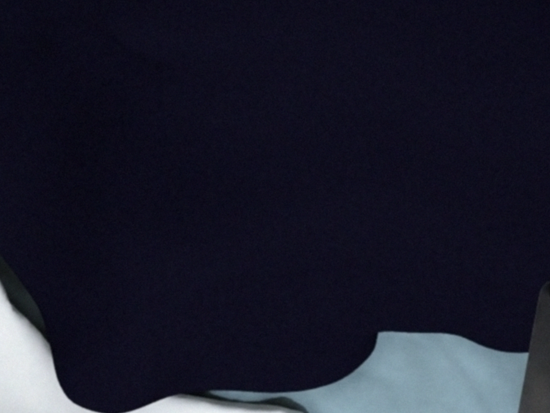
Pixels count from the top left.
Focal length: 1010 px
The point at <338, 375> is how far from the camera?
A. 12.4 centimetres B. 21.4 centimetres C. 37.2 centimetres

C.

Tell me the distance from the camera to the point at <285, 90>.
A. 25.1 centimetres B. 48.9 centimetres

A.

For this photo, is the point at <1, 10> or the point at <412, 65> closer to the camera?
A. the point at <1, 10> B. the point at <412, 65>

B.

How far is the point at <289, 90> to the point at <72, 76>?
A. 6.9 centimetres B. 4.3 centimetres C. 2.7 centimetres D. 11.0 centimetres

A.

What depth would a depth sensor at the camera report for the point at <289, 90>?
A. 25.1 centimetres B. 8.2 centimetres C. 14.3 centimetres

A.

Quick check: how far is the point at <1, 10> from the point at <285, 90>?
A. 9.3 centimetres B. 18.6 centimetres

A.

